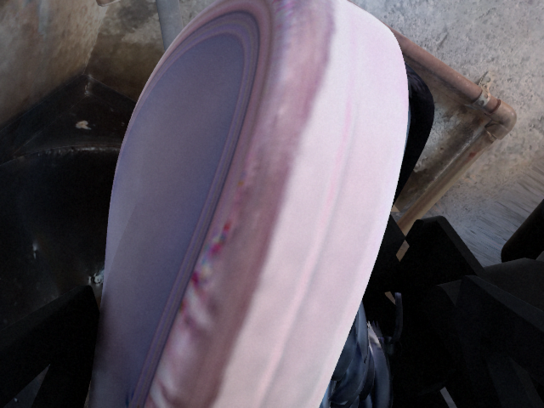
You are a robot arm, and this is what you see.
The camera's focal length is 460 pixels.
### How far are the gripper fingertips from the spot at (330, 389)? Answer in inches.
~2.0 inches

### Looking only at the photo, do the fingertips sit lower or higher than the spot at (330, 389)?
higher

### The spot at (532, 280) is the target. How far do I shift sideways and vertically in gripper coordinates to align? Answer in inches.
right: 4.8 inches / down: 2.4 inches

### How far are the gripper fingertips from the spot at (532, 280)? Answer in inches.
~6.2 inches

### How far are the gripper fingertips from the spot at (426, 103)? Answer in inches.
~2.3 inches

